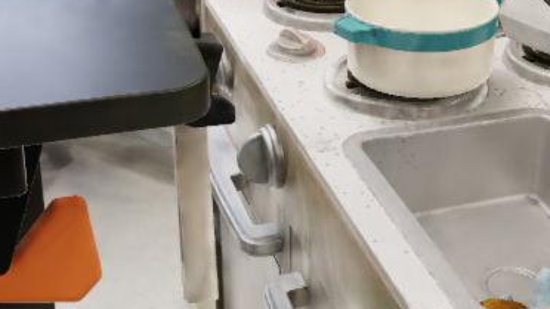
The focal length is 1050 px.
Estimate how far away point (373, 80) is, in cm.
82.1
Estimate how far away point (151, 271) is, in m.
1.61
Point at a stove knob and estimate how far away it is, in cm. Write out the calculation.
Location: (294, 37)
Edges: (276, 39), (313, 39)
Span in the image = 313 - 276 = 37 px
Actual span ≈ 3.4 cm
Depth = focal length * actual span / span in the image = 1050 * 3.4 / 37 = 96.5 cm
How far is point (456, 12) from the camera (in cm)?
89.8
